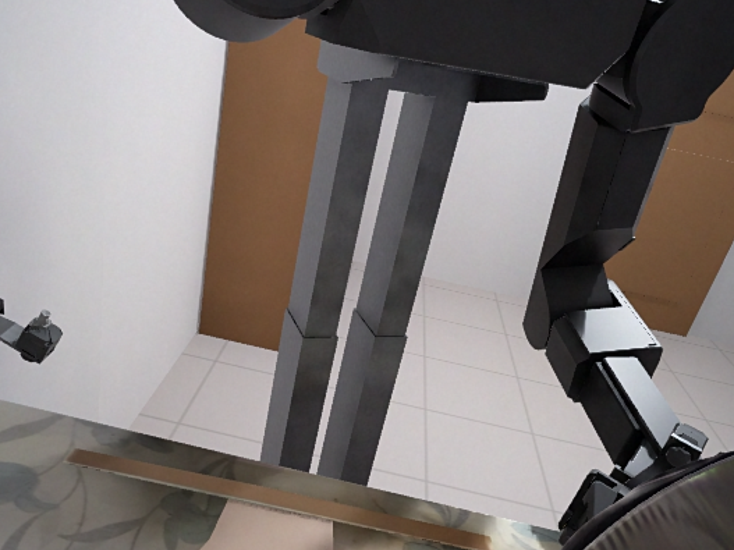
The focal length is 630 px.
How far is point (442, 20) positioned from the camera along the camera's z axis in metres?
0.499

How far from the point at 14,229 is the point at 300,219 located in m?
1.270

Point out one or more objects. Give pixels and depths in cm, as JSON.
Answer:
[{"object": "long brown strip", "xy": [141, 472], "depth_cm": 63.2}]

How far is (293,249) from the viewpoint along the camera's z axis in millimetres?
2302

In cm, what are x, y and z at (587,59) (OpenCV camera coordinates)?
(18.7, -18.4, 56.3)

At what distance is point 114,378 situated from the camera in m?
1.665

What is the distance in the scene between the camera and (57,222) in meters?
1.189

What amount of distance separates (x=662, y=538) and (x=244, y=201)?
6.630 ft

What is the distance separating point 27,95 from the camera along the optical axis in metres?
1.009

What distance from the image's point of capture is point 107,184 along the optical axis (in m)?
1.381

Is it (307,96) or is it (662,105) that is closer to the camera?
(662,105)

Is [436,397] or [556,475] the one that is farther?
[436,397]

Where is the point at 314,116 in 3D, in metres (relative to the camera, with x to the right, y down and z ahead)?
(-0.180, -0.526, 2.121)

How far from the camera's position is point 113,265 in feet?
4.928

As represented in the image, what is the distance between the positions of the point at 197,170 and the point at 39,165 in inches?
37.67

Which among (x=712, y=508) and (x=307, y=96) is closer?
(x=712, y=508)

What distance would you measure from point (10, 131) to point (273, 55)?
3.962ft

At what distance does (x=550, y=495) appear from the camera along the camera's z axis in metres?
2.021
